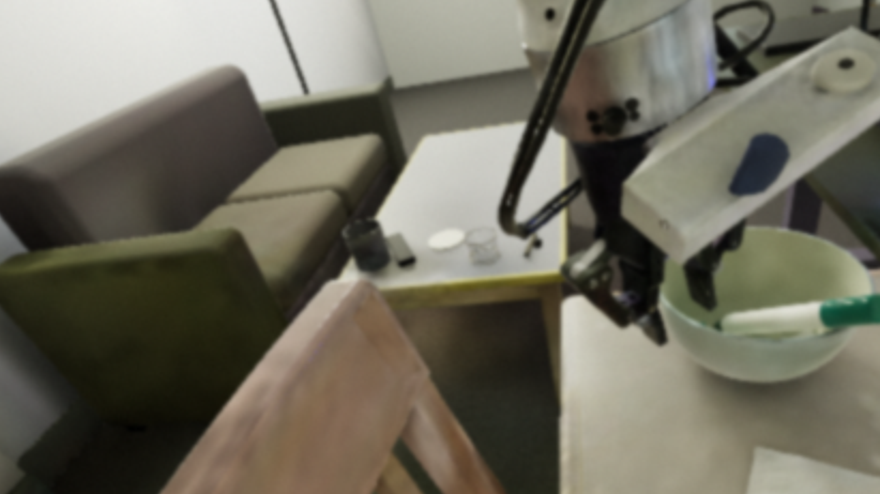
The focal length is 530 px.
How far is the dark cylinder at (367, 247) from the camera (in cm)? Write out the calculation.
Actual size ≈ 13.7 cm
Opposite edges: (358, 220), (375, 271)
Size in pixels = √((375 − 358)² + (271 − 220)²) = 54 px
Distance from the camera = focal length × actual size / size in pixels = 530 × 13.7 / 54 = 134.5 cm
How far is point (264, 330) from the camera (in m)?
1.338
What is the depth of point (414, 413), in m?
0.403
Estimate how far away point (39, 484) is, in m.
1.410
